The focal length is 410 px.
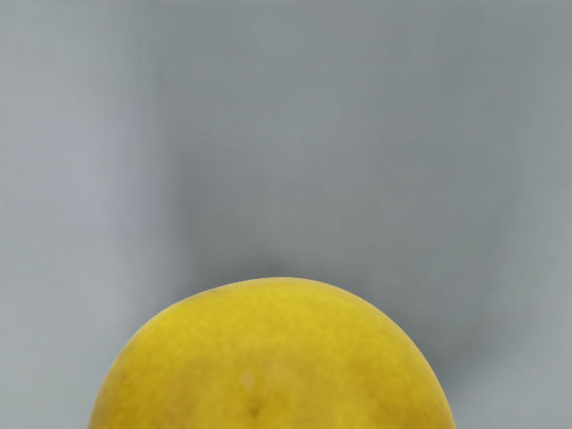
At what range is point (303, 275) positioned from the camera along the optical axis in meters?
0.136

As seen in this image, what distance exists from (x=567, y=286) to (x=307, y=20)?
0.120 meters

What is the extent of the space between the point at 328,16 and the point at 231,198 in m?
0.058

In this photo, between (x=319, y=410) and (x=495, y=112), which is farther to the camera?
(x=495, y=112)

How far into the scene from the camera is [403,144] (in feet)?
0.395

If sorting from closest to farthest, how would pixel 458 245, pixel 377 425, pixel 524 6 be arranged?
pixel 377 425, pixel 524 6, pixel 458 245

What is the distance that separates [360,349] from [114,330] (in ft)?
0.333

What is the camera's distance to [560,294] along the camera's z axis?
138mm

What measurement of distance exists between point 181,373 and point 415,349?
0.048 m

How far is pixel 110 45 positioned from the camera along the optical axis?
111 mm

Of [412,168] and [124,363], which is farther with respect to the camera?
[412,168]

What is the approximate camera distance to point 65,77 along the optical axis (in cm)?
11.4

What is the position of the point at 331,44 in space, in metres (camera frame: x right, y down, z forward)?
(0.012, -0.046, 0.111)

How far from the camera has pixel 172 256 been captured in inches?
5.27

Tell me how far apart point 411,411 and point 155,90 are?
0.331ft

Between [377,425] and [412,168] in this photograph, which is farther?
[412,168]

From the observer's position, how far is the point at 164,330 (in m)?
0.084

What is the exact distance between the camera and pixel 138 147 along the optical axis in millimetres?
121

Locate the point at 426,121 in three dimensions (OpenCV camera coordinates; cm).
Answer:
(4.0, -2.7, 11.8)

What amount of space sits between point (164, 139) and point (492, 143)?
9.6cm

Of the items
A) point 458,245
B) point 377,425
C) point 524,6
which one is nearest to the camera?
point 377,425

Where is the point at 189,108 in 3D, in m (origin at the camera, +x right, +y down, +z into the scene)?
(-0.028, -0.030, 0.117)

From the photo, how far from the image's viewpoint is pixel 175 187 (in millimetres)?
126
